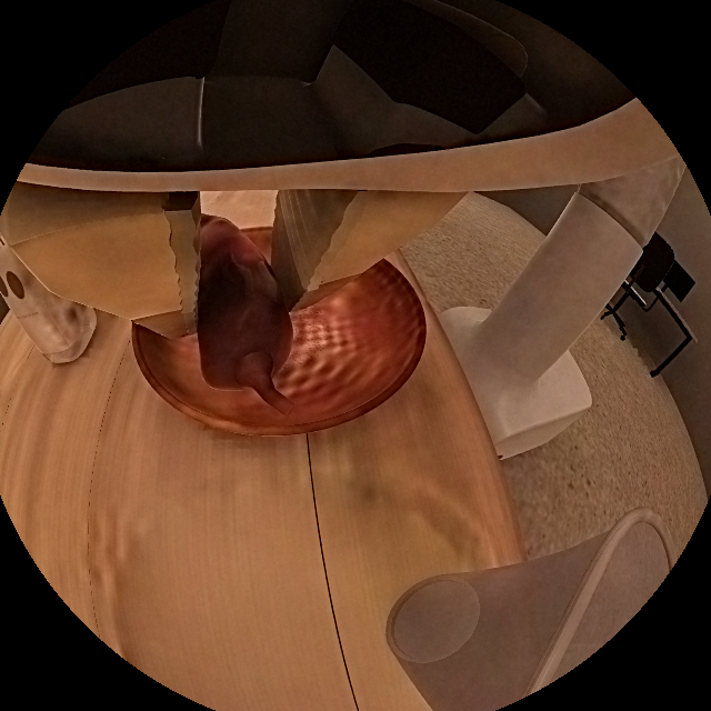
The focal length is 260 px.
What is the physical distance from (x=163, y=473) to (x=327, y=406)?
116 mm

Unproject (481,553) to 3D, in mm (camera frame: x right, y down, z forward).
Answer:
(86, 135, 129)

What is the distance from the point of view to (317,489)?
143 mm

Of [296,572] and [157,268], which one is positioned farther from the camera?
[296,572]

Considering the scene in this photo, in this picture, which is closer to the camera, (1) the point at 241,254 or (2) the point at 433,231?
(1) the point at 241,254

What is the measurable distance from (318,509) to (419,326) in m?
0.138

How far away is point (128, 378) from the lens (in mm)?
151

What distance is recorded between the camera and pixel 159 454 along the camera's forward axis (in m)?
0.128

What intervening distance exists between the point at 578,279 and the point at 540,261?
0.077 metres

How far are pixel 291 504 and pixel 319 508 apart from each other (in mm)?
16

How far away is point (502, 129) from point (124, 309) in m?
0.080

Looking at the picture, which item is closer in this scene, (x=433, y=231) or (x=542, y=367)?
(x=542, y=367)

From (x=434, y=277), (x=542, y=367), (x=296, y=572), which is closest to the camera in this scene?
(x=296, y=572)

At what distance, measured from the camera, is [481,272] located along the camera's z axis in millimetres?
1466

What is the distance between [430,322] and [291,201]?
9.06 inches

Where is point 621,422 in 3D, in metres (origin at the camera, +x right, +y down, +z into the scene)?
(1.561, 0.394, 0.940)

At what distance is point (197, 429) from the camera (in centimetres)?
14.6

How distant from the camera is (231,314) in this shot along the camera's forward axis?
0.234ft

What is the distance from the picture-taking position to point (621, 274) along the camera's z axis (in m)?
0.244

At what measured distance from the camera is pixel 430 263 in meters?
1.345

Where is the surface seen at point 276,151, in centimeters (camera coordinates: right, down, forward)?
(-1.1, -2.9, 2.9)

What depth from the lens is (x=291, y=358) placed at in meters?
0.189

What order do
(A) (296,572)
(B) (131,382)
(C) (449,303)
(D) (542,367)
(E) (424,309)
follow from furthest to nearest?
(C) (449,303), (D) (542,367), (E) (424,309), (B) (131,382), (A) (296,572)
